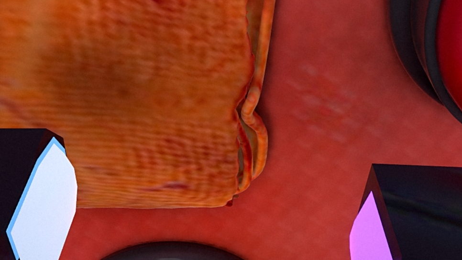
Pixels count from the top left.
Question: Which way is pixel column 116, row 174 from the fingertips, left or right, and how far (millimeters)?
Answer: 30 mm left

